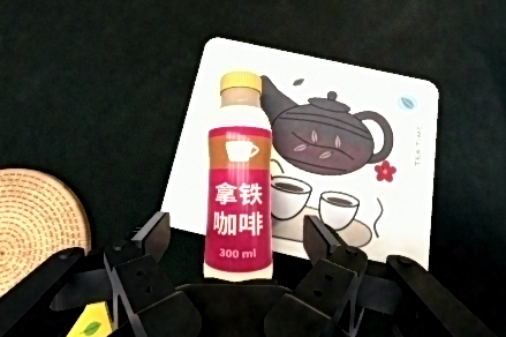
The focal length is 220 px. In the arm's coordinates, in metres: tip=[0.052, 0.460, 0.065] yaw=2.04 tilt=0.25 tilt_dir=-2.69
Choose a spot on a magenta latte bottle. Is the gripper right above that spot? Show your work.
Magenta latte bottle: at (228, 169)
Where the gripper would land: (237, 218)
Gap right in the image ≈ -0.008 m
Gap up in the image ≈ 0.038 m
Image right, in the arm's axes = (cos(yaw), sin(yaw)) = (cos(2.04), sin(2.04)) = (-0.452, 0.892)
Image up, in the arm's axes = (-sin(yaw), cos(yaw)) = (-0.892, -0.452)
Move = gap right × image right + gap up × image up = -0.008 × (-0.452, 0.892) + 0.038 × (-0.892, -0.452) = (-0.030, -0.024) m
Target = tip + move = (0.052, 0.460) + (-0.030, -0.024) = (0.022, 0.436) m
Length of the move = √((-0.030)² + (-0.024)²) = 0.038 m
Lined up (within 0.02 m)? 0.038 ≥ 0.02, so no
